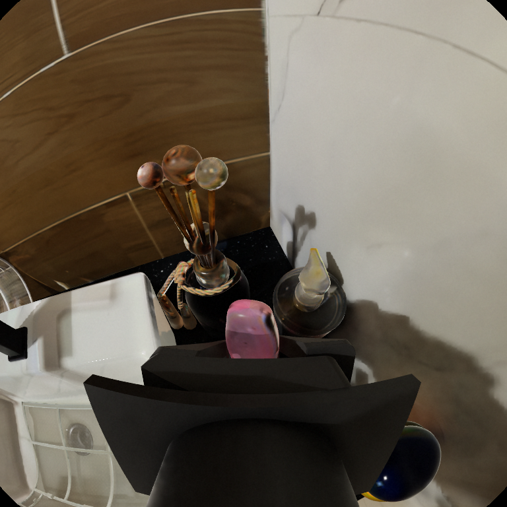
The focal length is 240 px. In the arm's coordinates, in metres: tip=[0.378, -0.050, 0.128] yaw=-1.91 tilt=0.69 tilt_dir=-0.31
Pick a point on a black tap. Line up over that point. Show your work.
Black tap: at (18, 350)
Going straight down, the gripper lands at: (255, 363)
Error right in the picture ≈ -0.288 m
Error up in the picture ≈ -0.036 m (measured in the arm's xy plane; from this camera angle, the point appears above the landing spot)
Picture right, in the arm's axes = (cos(yaw), sin(yaw)) = (cos(-1.91), sin(-1.91)) = (-0.333, -0.943)
Picture up, in the arm's axes = (-sin(yaw), cos(yaw)) = (0.943, -0.333)
Move = error right * picture right + error up * picture up = -0.288 * (-0.333, -0.943) + (-0.036) * (0.943, -0.333) = (0.062, 0.284) m
Goal = tip + move = (0.378, -0.050) + (0.062, 0.284) = (0.440, 0.234) m
Length of the move = sqrt(0.062^2 + 0.284^2) = 0.291 m
Lined up before moving (within 0.02 m)? 0.291 >= 0.02, so no
